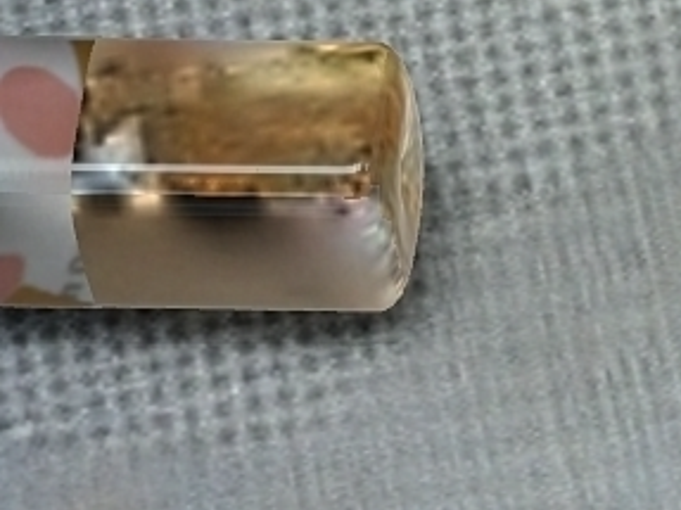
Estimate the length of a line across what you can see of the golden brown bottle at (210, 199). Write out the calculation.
Real span ≈ 6.4 cm
Edge pixels: (209, 307), (212, 40)
Span in pixels = sqrt((212 - 209)^2 + (307 - 40)^2) = 267 px
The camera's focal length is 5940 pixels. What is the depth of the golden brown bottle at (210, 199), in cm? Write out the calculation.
Distance from the camera = focal length * real span / span in pixels = 5940 * 6.4 / 267 = 142.4 cm
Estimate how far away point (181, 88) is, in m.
1.402
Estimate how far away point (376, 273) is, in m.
1.403
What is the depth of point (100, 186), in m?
1.390
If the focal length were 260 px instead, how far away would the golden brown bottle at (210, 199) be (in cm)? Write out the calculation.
Distance from the camera = focal length * real span / span in pixels = 260 * 6.4 / 267 = 6.2 cm
